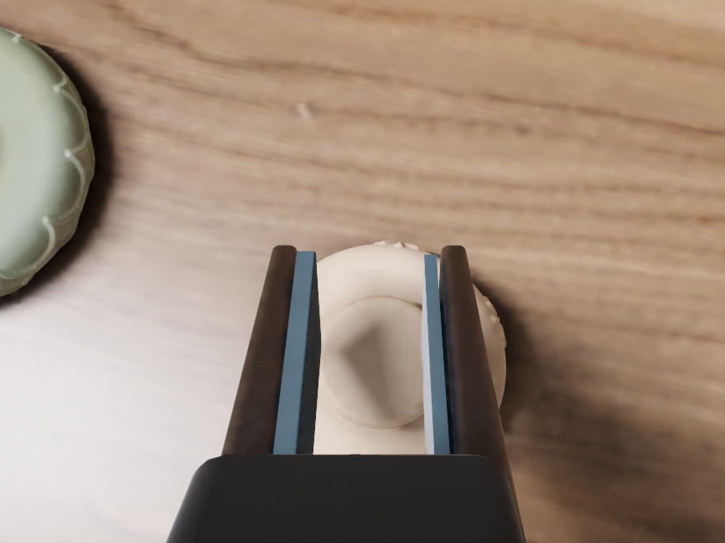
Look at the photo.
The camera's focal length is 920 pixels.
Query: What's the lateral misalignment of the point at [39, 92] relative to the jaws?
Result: left 7.0 centimetres
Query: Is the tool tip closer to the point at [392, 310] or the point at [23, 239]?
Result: the point at [392, 310]
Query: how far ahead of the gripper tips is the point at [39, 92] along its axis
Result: 5.6 centimetres
